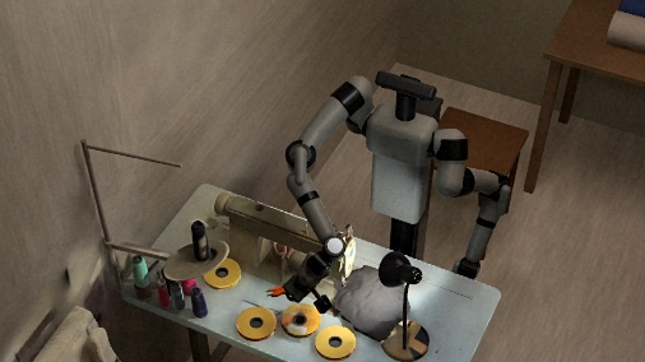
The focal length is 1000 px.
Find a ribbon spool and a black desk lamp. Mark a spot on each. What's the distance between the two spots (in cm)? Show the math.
Ribbon spool: pixel (347, 342), depth ~ 301.5 cm
Black desk lamp: pixel (414, 335), depth ~ 302.7 cm
Gap across the image ~ 20.5 cm
Depth gap = 302.7 - 301.5 = 1.2 cm
Distance = sqrt(gap across the image**2 + depth gap**2) = sqrt(20.5**2 + 1.2**2) = 20.5 cm
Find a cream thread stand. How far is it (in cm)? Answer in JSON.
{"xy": [186, 270], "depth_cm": 290.9}
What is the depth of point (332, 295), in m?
3.151
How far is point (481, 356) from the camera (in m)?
3.955
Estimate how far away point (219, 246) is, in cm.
296.9
